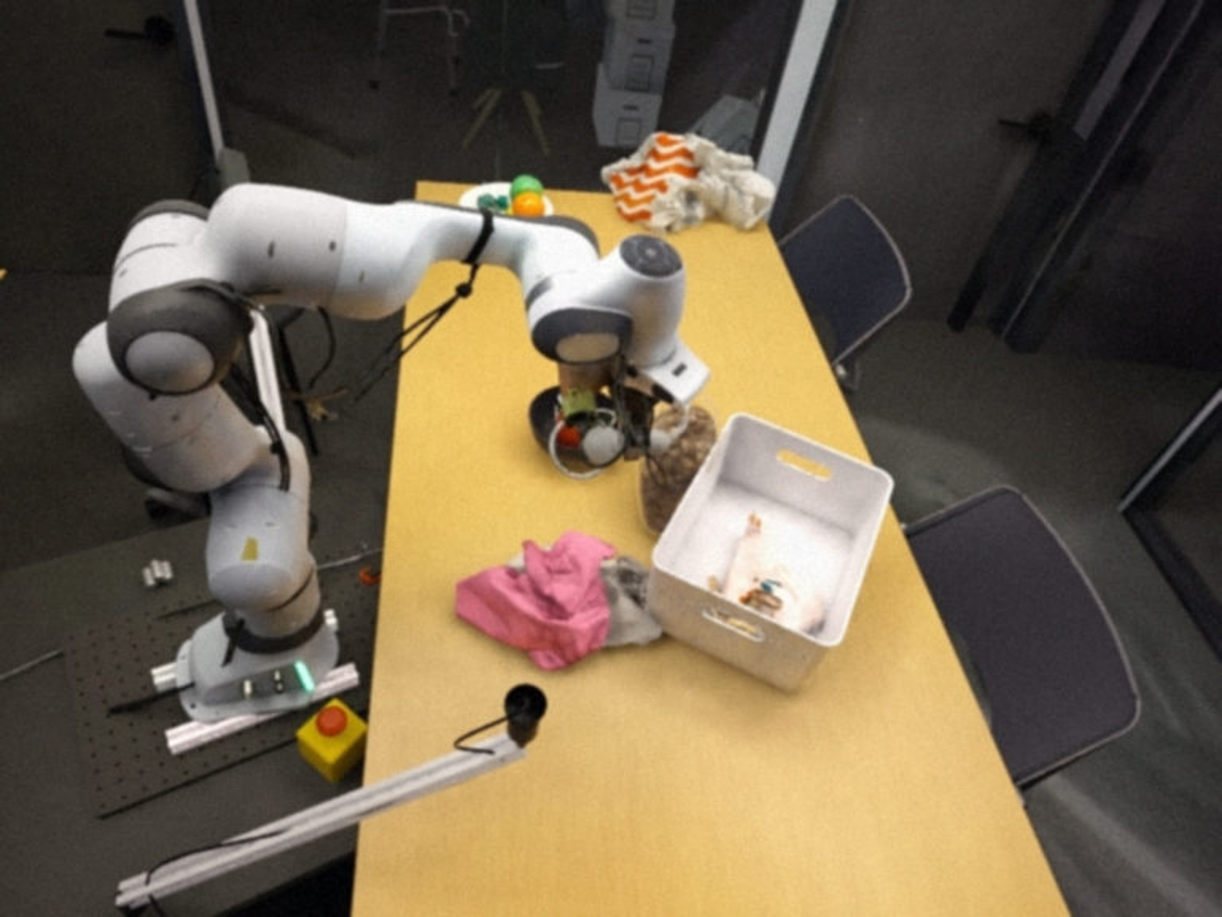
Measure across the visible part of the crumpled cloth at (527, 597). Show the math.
Physical size: about 22.8 cm
Opposite edges: (456, 590), (607, 605)
Size in pixels = sqrt((607 - 456)^2 + (605 - 590)^2) = 152 px
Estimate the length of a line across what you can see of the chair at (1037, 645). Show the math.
Physical size: about 45.8 cm
Opposite edges: (972, 496), (1085, 756)
Size in pixels = sqrt((1085 - 972)^2 + (756 - 496)^2) = 283 px
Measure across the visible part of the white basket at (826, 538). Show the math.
Physical size: about 29.4 cm
Opposite edges: (678, 507), (857, 591)
Size in pixels = sqrt((857 - 678)^2 + (591 - 507)^2) = 198 px
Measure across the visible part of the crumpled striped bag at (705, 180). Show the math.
Physical size: about 39.4 cm
Opposite edges: (610, 187), (762, 176)
Size in pixels = sqrt((762 - 610)^2 + (187 - 176)^2) = 152 px
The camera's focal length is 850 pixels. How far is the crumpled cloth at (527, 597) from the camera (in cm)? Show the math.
Depth = focal length * physical size / size in pixels = 850 * 22.8 / 152 = 127.5 cm
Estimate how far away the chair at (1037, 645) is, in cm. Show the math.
Depth = focal length * physical size / size in pixels = 850 * 45.8 / 283 = 137.6 cm
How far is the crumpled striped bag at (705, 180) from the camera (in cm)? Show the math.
Depth = focal length * physical size / size in pixels = 850 * 39.4 / 152 = 220.3 cm
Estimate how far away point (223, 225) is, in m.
0.743
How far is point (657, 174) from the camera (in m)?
2.105
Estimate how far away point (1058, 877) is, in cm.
215.3
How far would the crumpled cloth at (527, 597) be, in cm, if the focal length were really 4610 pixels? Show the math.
Depth = focal length * physical size / size in pixels = 4610 * 22.8 / 152 = 691.5 cm
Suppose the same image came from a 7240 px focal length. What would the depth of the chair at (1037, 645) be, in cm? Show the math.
Depth = focal length * physical size / size in pixels = 7240 * 45.8 / 283 = 1171.7 cm
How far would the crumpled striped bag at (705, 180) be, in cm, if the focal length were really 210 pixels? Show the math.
Depth = focal length * physical size / size in pixels = 210 * 39.4 / 152 = 54.4 cm
